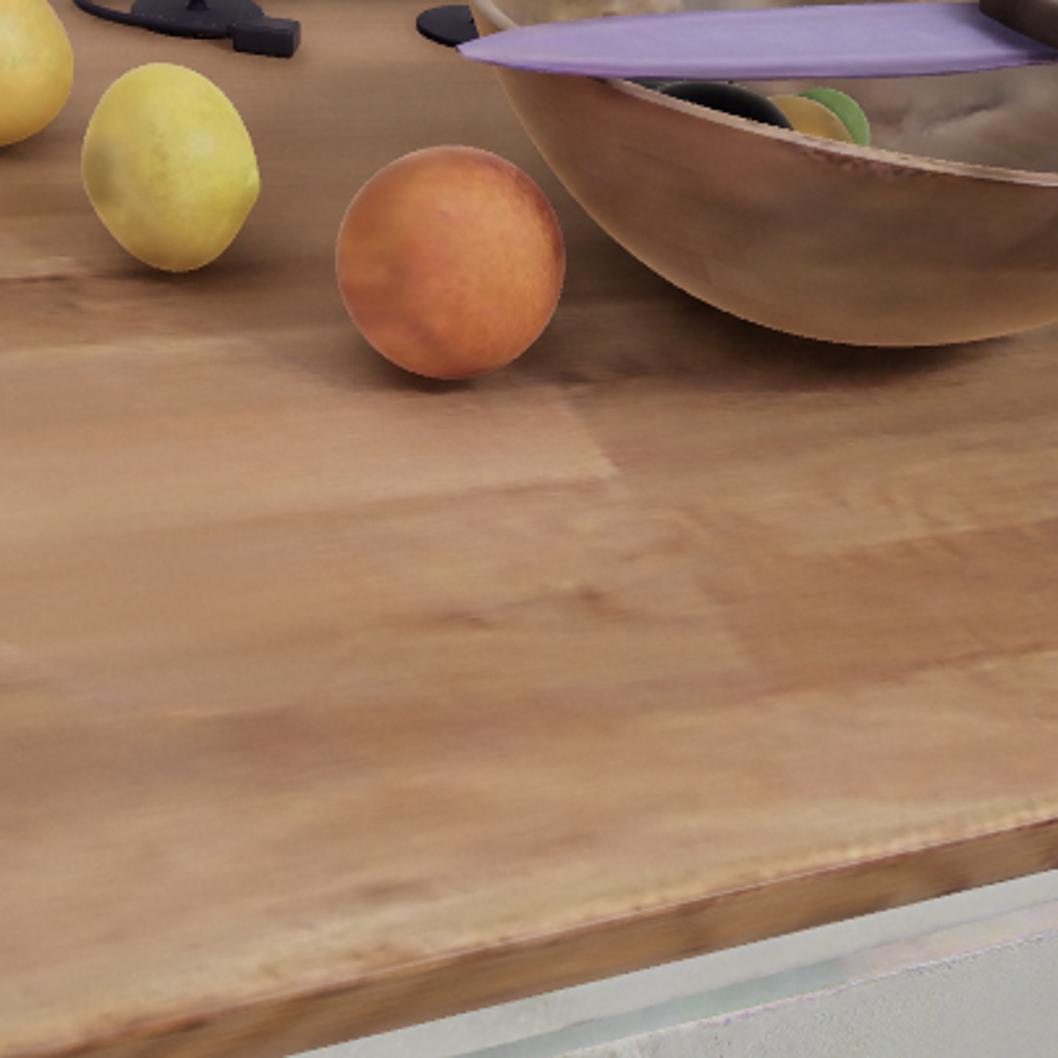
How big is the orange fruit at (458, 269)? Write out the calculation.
Physical size ~ 7.6 cm
Opposite edges: (369, 179), (532, 343)
Size in pixels = sqrt((532 - 369)**2 + (343 - 179)**2) = 231 px
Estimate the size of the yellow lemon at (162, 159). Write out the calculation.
Physical size ~ 6.7 cm
Opposite edges: (102, 99), (235, 232)
Size in pixels = sqrt((235 - 102)**2 + (232 - 99)**2) = 188 px
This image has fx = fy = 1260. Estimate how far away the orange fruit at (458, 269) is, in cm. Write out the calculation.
Depth = focal length * physical size / size in pixels = 1260 * 7.6 / 231 = 41.5 cm
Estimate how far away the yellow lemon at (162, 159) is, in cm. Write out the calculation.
Depth = focal length * physical size / size in pixels = 1260 * 6.7 / 188 = 44.9 cm
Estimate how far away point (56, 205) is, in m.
0.53
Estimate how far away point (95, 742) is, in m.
0.30
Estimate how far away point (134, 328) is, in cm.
45.6
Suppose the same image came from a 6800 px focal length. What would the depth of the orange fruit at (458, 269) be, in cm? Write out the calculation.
Depth = focal length * physical size / size in pixels = 6800 * 7.6 / 231 = 223.7 cm
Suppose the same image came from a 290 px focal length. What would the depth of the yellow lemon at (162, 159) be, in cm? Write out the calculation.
Depth = focal length * physical size / size in pixels = 290 * 6.7 / 188 = 10.3 cm
